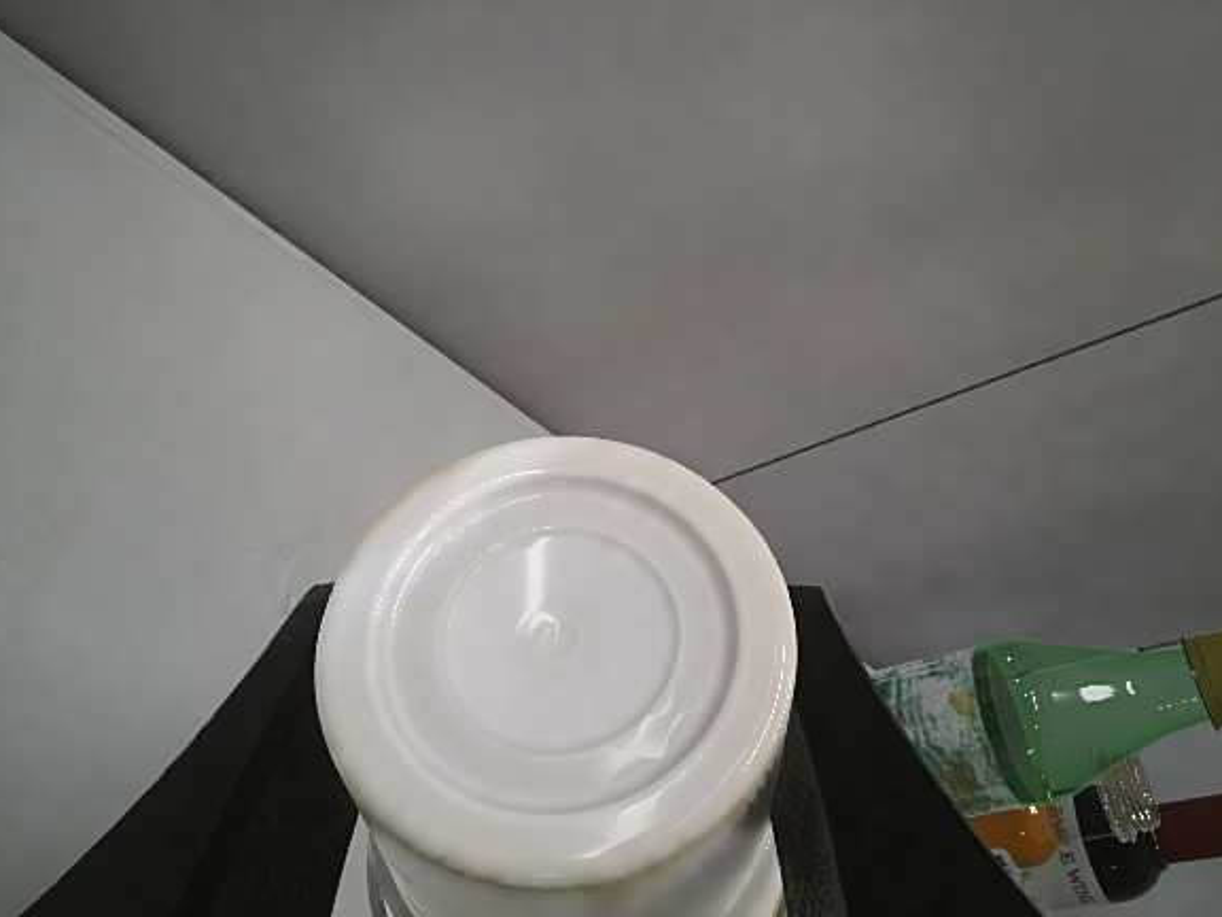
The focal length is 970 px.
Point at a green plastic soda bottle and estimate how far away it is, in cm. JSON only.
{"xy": [1004, 752], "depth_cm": 35.1}
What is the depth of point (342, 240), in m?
0.37
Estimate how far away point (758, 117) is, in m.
0.33
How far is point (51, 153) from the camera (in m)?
0.29
